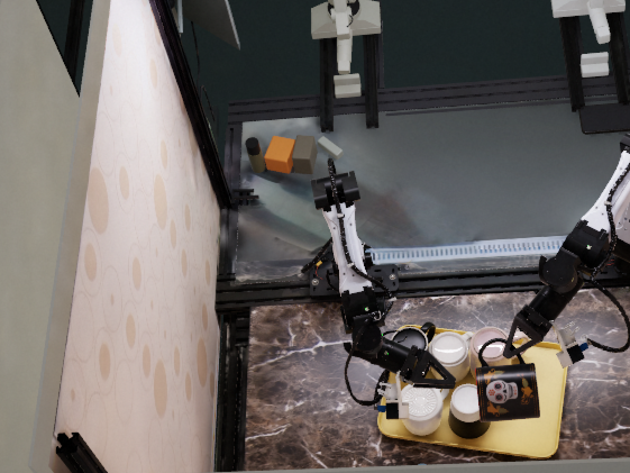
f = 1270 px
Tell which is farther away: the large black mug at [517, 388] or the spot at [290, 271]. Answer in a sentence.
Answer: I'd go with the spot at [290, 271].
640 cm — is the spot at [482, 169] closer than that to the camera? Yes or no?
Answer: yes
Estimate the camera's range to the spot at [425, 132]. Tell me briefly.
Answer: Maybe 311 cm.
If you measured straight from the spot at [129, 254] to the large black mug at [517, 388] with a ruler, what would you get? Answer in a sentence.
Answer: I'd say 76 cm.
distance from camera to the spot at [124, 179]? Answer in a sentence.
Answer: The spot at [124, 179] sits about 218 cm away.
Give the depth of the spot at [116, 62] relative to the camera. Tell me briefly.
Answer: Roughly 219 cm.
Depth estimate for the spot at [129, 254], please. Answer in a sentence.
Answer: That's 218 cm.
